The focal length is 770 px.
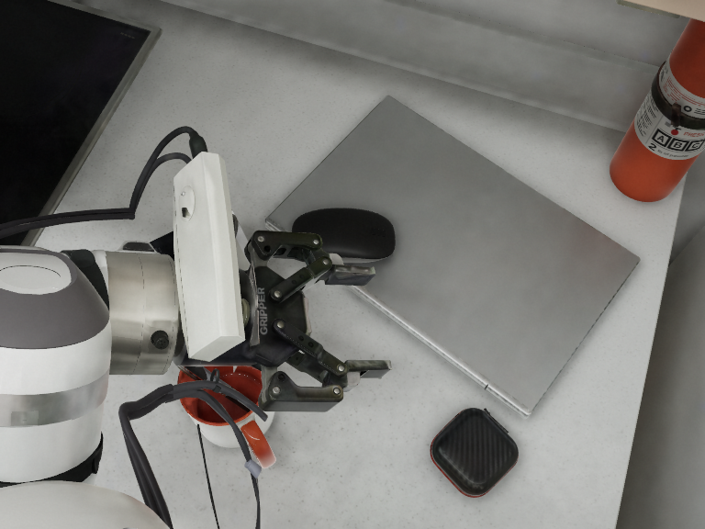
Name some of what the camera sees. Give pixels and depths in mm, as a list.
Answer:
- small black case [456, 447]: 755 mm
- silver laptop [525, 265]: 855 mm

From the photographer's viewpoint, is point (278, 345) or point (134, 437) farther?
point (278, 345)

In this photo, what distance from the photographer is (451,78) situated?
988 mm

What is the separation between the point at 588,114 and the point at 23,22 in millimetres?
738

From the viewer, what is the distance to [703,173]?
100.4 centimetres

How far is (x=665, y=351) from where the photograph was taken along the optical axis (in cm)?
101.6

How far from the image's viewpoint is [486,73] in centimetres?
96.1

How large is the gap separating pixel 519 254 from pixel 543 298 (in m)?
0.057

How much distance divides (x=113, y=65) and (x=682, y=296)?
2.612 ft

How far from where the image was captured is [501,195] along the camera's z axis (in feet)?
2.932

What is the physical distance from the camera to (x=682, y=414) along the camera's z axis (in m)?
0.879

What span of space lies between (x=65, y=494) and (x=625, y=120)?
86.1cm

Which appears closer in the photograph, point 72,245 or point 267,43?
point 72,245

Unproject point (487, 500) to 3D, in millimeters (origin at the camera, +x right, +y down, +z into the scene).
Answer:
(134, 233, 765)

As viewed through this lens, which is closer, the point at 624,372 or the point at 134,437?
the point at 134,437

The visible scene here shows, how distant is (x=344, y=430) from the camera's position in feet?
2.605

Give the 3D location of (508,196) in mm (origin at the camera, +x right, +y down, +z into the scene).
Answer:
(179, -79, 893)

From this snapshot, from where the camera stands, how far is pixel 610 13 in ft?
2.736
